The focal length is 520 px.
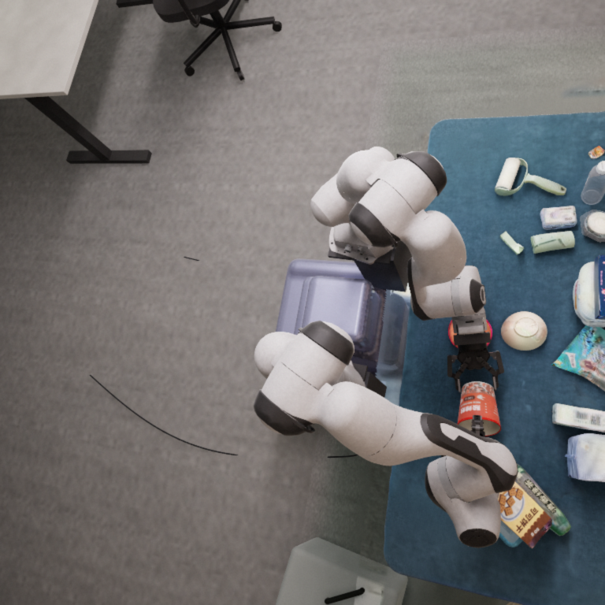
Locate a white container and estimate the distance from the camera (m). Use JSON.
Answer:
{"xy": [586, 307], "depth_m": 1.335}

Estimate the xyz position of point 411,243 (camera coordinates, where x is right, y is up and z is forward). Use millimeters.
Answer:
(221, 120, 1057)

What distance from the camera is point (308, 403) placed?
2.937ft

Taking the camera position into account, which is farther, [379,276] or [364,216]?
[379,276]

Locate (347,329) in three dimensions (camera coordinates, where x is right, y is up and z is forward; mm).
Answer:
(139, -83, 1599)

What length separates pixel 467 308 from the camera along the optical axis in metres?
1.296

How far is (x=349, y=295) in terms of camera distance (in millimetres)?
1629

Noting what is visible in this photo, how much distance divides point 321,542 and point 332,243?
1244 mm

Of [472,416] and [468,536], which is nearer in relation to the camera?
[468,536]

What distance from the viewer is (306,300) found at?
1751 millimetres

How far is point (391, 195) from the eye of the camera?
1022mm

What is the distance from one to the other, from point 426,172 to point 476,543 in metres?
0.729

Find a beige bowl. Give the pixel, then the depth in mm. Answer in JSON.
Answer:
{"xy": [525, 338], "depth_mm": 1421}

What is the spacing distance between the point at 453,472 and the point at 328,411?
323 millimetres

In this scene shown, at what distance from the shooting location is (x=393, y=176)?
103.4 centimetres

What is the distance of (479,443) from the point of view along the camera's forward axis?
38.24 inches

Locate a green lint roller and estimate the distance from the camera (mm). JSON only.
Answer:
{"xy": [505, 181], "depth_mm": 1569}

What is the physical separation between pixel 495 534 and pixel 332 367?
18.49 inches

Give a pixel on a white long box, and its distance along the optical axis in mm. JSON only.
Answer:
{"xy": [585, 417], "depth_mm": 1303}

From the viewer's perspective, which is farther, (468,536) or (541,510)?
(541,510)

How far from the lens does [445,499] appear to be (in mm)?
1025
